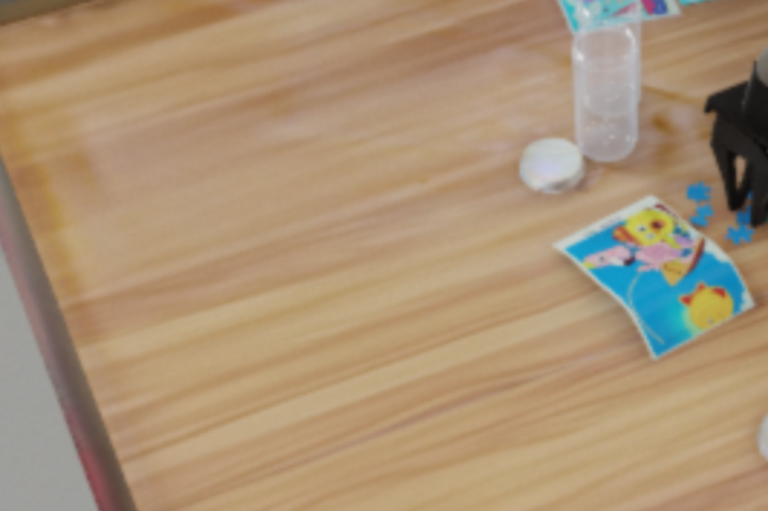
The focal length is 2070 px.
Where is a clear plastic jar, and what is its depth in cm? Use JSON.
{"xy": [593, 59], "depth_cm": 171.9}
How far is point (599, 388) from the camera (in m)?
1.655
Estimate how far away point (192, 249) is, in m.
1.763
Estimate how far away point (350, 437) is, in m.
1.632
